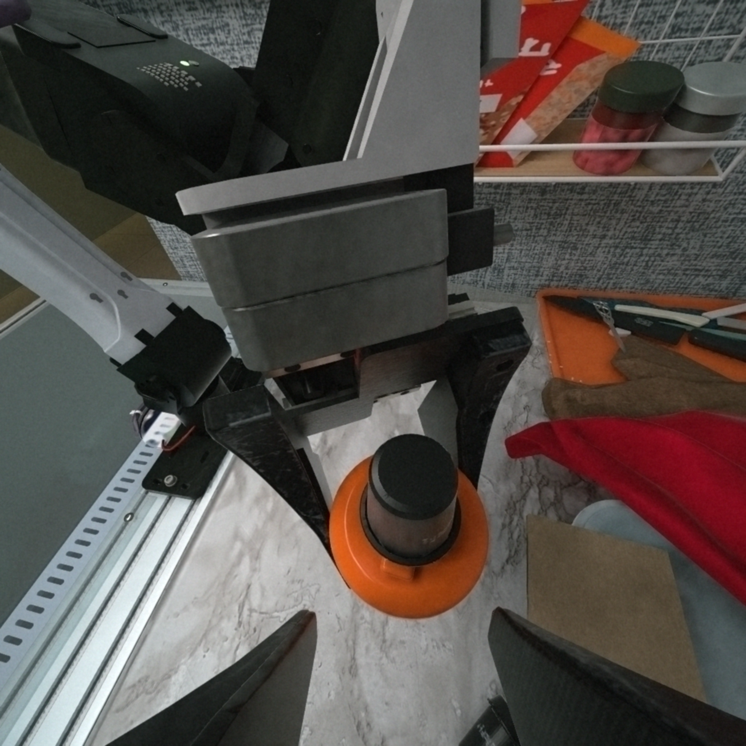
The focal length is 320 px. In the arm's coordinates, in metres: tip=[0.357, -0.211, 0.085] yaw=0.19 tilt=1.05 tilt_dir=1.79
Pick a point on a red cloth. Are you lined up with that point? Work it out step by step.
Red cloth: pixel (691, 448)
Spot straight below the gripper: (404, 611)
Gap right in the image ~ 0.239 m
Gap up in the image ~ 0.113 m
Image right, in the arm's axes = (cos(yaw), sin(yaw)) = (cos(0.19), sin(0.19)) = (0.982, 0.189)
Image up, in the arm's axes = (-sin(yaw), cos(yaw)) = (-0.189, 0.982)
Move = gap right * image right + gap up * image up = 0.239 * (0.982, 0.189) + 0.113 * (-0.189, 0.982) = (0.213, 0.156) m
New position = tip + move = (0.357, -0.211) + (0.213, 0.156) = (0.570, -0.055) m
Length of the move = sqrt(0.213**2 + 0.156**2) = 0.264 m
Lined up (within 0.02 m)? 0.264 >= 0.02, so no
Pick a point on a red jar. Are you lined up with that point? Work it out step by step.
Red jar: pixel (615, 128)
Spot straight below the gripper: (404, 611)
Gap right in the image ~ 0.214 m
Gap up in the image ~ 0.347 m
Image right, in the arm's axes = (cos(yaw), sin(yaw)) = (cos(0.19), sin(0.19)) = (0.982, 0.189)
Image up, in the arm's axes = (-sin(yaw), cos(yaw)) = (-0.189, 0.982)
Move = gap right * image right + gap up * image up = 0.214 * (0.982, 0.189) + 0.347 * (-0.189, 0.982) = (0.145, 0.381) m
New position = tip + move = (0.357, -0.211) + (0.145, 0.381) = (0.502, 0.170) m
Length of the move = sqrt(0.145**2 + 0.381**2) = 0.408 m
Lined up (within 0.02 m)? 0.408 >= 0.02, so no
